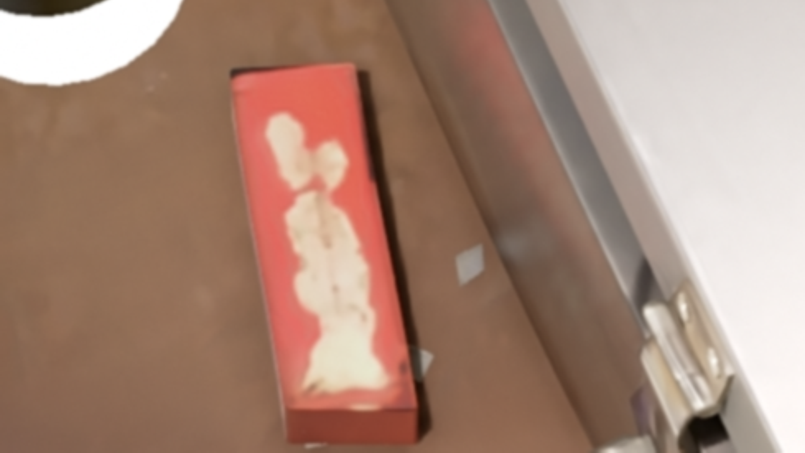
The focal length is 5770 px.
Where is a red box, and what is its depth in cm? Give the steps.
Position in the image: (326, 389)
Opposite edges: (291, 66), (355, 444)
Span in pixels = √((355 - 291)² + (444 - 66)²) = 383 px
Real span ≈ 12.2 cm
Distance from the camera = focal length · real span / span in pixels = 5770 · 12.2 / 383 = 183.8 cm
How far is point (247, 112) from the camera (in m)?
1.831
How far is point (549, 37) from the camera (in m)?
1.641
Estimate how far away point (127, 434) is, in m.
1.826
